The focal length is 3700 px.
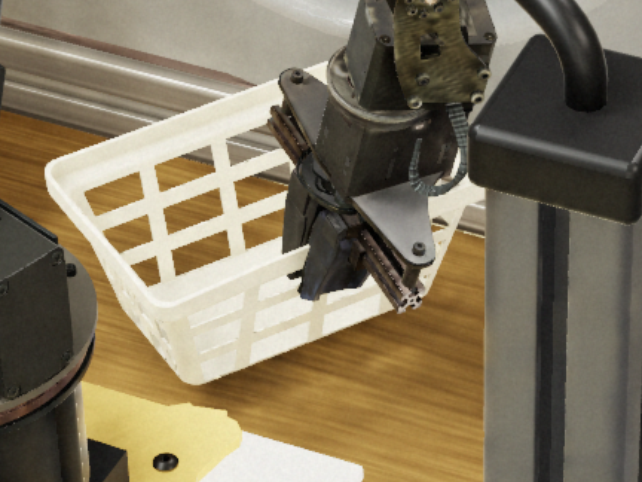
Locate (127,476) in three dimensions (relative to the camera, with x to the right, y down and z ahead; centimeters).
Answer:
(-6.5, 7.8, 123.2)

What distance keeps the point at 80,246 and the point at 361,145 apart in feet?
0.72

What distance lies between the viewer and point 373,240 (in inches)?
52.80

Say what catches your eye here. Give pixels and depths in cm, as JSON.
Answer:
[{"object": "white plastic basket", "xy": [214, 308], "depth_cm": 143.9}]

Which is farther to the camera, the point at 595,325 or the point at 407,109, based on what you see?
the point at 407,109

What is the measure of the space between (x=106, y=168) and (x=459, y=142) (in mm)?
181

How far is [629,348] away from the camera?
94.1 centimetres

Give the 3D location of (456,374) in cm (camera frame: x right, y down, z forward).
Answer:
(5.3, 5.1, 143.2)

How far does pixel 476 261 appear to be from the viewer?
148.5 centimetres

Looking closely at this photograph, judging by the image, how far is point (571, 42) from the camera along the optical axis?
2.970 ft

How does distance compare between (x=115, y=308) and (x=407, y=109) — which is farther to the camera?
(x=115, y=308)

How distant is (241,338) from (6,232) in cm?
27.7

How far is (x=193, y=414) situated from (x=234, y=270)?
19.7 centimetres

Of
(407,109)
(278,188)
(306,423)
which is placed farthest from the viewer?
(278,188)

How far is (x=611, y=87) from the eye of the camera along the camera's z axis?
92.2 centimetres

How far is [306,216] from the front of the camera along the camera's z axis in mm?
1360

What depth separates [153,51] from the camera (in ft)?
5.01

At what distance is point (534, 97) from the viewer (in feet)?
3.02
